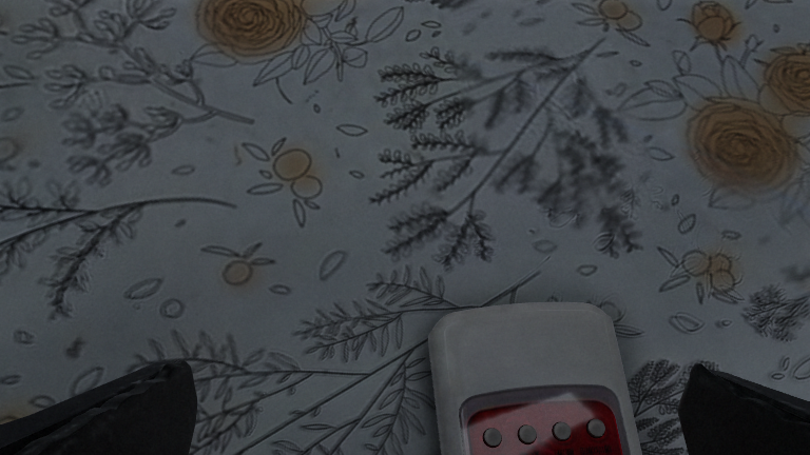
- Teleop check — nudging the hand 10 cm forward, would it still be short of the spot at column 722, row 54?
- Yes
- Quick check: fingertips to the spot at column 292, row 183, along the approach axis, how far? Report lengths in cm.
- 12.6 cm
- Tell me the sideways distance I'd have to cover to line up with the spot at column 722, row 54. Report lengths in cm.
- 11.3 cm right
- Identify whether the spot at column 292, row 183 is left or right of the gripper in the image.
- Left
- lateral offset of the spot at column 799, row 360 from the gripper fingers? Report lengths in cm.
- 11.7 cm right
